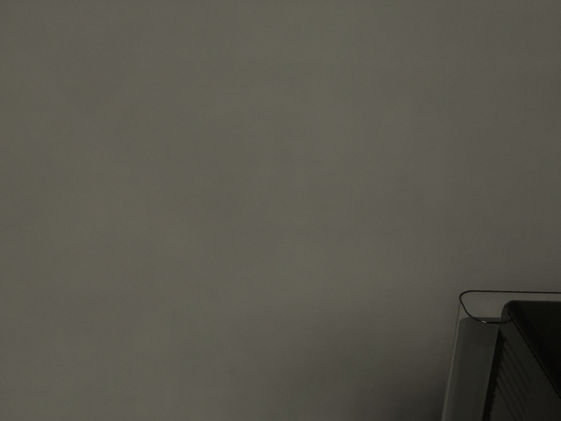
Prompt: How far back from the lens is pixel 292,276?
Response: 482 mm

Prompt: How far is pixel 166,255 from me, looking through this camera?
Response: 476 mm

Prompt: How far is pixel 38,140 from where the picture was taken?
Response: 443 mm

